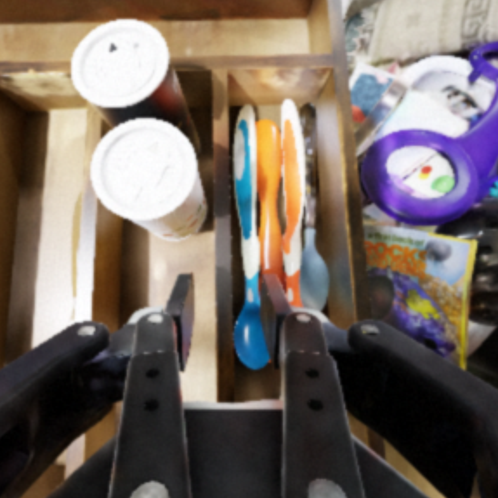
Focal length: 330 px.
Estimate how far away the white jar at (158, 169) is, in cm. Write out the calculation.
True span: about 4.1 cm
Endpoints: (131, 220), (179, 130)
Span in the image = sqrt((179 - 131)^2 + (220 - 130)^2) = 102 px
Depth = focal length * true span / span in the image = 330 * 4.1 / 102 = 13.3 cm
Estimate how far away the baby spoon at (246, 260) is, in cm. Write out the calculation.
True span: about 15.4 cm
Endpoints: (238, 116), (252, 367)
Span in the image = sqrt((252 - 238)^2 + (367 - 116)^2) = 251 px
Depth = focal length * true span / span in the image = 330 * 15.4 / 251 = 20.2 cm
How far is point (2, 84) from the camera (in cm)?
20.0
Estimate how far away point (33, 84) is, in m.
0.200
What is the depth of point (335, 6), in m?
0.198
